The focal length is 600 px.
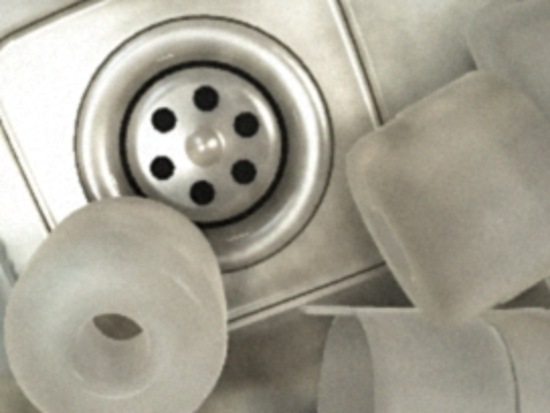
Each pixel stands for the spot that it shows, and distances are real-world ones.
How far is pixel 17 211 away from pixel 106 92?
0.04m

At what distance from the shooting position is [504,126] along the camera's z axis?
123 millimetres

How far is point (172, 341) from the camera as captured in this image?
0.410 feet

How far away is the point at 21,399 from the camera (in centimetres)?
16.5

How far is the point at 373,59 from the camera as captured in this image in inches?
6.27

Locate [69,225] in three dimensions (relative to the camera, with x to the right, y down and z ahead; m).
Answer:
(-0.047, 0.004, 0.134)

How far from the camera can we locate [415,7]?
158mm

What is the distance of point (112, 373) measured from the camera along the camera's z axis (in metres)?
0.13

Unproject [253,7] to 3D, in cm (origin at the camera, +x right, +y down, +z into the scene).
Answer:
(-0.4, -5.3, 15.4)

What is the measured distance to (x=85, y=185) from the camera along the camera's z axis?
0.16 m

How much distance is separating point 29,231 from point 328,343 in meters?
0.09

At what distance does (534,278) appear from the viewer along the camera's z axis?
0.431 ft

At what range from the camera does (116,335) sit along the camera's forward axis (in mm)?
168

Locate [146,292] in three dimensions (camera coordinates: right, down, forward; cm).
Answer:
(-2.7, 1.8, 12.2)
